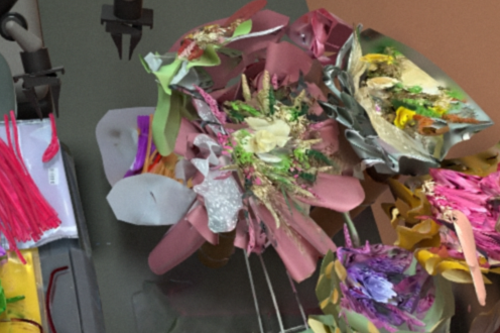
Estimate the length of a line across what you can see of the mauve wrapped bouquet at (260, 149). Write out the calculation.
Physical size ≈ 45.3 cm
Edge pixels: (254, 252), (268, 40)
Size in the image = √((268 - 254)² + (252 - 40)²) = 212 px
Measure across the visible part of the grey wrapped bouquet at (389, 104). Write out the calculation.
Physical size ≈ 23.8 cm
Edge pixels: (349, 142), (434, 63)
Size in the image = √((434 - 349)² + (142 - 63)²) = 116 px
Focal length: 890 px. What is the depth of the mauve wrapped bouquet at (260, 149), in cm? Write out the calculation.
Distance from the camera = focal length × physical size / size in the image = 890 × 45.3 / 212 = 190.2 cm
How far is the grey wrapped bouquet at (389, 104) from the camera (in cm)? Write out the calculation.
Distance from the camera = focal length × physical size / size in the image = 890 × 23.8 / 116 = 182.6 cm
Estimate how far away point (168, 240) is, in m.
2.14
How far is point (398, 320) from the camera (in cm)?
172.0
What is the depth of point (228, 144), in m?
1.89
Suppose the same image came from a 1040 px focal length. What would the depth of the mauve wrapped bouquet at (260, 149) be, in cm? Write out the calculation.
Distance from the camera = focal length × physical size / size in the image = 1040 × 45.3 / 212 = 222.2 cm
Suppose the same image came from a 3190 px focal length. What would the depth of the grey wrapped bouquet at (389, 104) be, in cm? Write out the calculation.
Distance from the camera = focal length × physical size / size in the image = 3190 × 23.8 / 116 = 654.5 cm
